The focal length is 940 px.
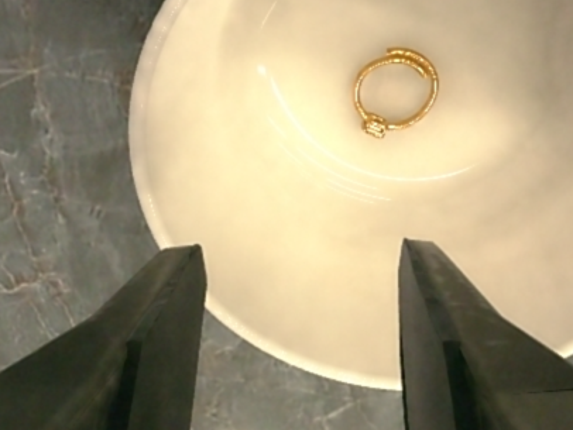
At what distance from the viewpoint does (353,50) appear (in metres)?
0.237

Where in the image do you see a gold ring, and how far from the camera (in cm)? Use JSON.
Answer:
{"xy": [402, 55], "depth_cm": 23.4}

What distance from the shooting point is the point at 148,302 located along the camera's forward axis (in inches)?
4.59

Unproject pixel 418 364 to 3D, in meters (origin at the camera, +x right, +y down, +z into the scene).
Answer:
(0.017, 0.020, 0.123)

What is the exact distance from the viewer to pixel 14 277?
11.51 inches

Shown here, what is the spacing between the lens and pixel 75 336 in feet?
0.341

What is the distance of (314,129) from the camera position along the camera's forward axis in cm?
24.9

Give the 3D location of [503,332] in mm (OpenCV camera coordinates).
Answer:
(24, 13, 104)

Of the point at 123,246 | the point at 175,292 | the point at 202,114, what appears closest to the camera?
the point at 175,292

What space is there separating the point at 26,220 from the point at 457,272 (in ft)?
0.605

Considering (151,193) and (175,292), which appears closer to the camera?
(175,292)

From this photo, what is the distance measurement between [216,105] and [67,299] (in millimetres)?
100

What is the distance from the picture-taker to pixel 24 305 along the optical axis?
298 mm

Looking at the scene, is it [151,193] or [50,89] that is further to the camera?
[50,89]

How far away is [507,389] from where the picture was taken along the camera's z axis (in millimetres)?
88

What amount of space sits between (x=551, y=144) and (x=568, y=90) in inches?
0.56

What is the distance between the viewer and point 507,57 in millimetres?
234

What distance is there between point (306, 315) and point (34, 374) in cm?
13.4
